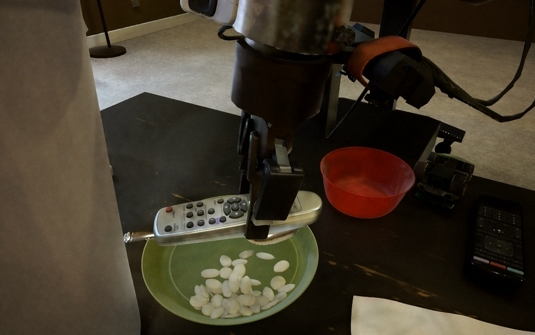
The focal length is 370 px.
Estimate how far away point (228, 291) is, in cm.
36.0
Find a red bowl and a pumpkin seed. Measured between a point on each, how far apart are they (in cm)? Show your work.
Red bowl: at (371, 172), depth ≈ 53.2 cm
Pumpkin seed: at (232, 287), depth ≈ 36.4 cm
Gap in the image plane ≈ 21.7 cm
Depth gap = 53.2 − 36.4 = 16.8 cm
Straight-line distance = √(gap in the image plane² + depth gap²) = √(21.7² + 16.8²) = 27.4 cm
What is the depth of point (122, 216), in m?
0.463
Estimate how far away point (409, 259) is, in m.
0.412
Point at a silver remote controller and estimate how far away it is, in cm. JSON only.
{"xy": [232, 218], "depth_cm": 34.9}
